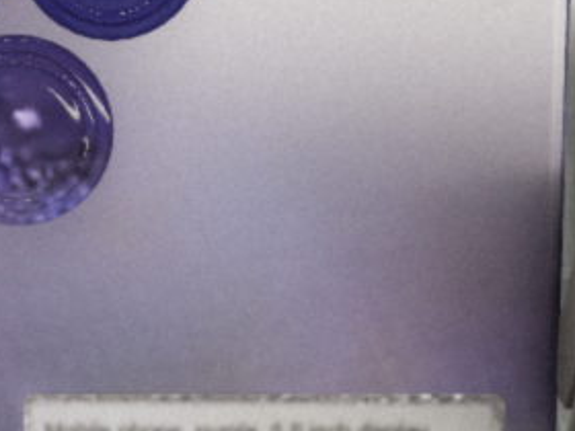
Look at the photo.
Is the spot at pixel x=440, y=206 less than 3 in out from the lens?
=> No
Estimate the distance from the camera to the spot at pixel x=161, y=206. Give it in inches.
=> 6.1 in or so.
Can you tell how far the spot at pixel x=40, y=191 is from the camera in inches?
=> About 6.0 in from the camera.
Report the point-to-point distance between the spot at pixel x=487, y=341 and the spot at pixel x=319, y=189. Give it in inches.
=> About 0.9 in apart.
Determine whether the spot at pixel x=167, y=372 is located at a distance greater than 4 in from the camera.
=> Yes
Guess how far the spot at pixel x=11, y=91 is from the lens. Give it in inches.
=> Around 5.9 in.
What distance separates the spot at pixel x=319, y=189 from the camera in inches?
=> Somewhere near 6.2 in.
